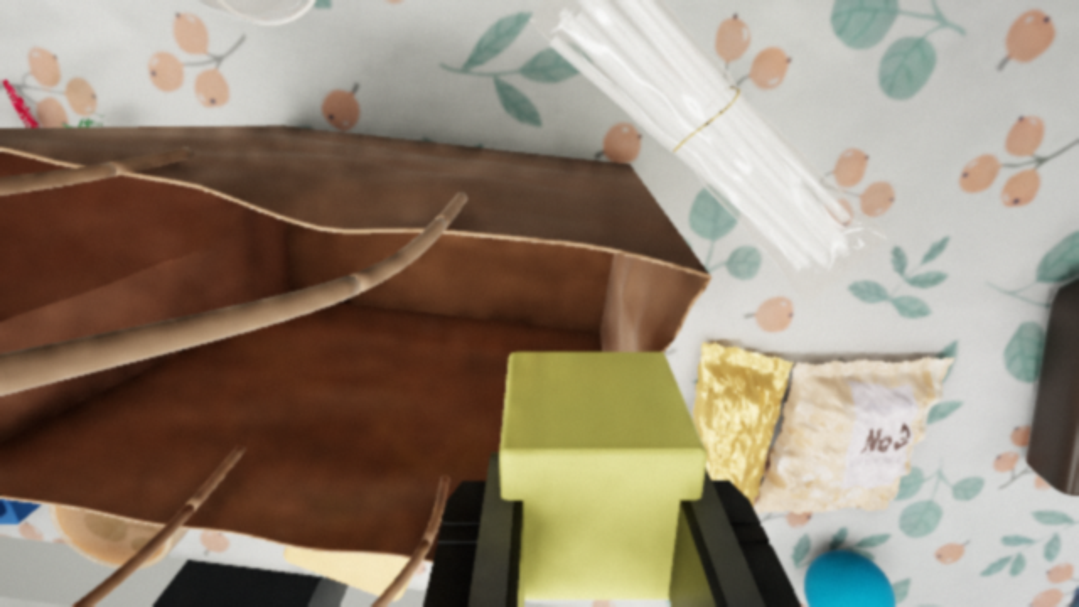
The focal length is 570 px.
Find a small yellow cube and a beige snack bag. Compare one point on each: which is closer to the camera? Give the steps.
Small yellow cube: at (611, 513), depth ≈ 9.6 cm
Beige snack bag: at (879, 402), depth ≈ 37.1 cm
Comparison: 9.6 < 37.1
Closer: small yellow cube
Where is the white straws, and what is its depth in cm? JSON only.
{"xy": [688, 122], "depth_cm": 31.2}
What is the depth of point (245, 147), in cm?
21.8
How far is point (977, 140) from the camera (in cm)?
33.1
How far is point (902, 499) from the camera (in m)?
0.428
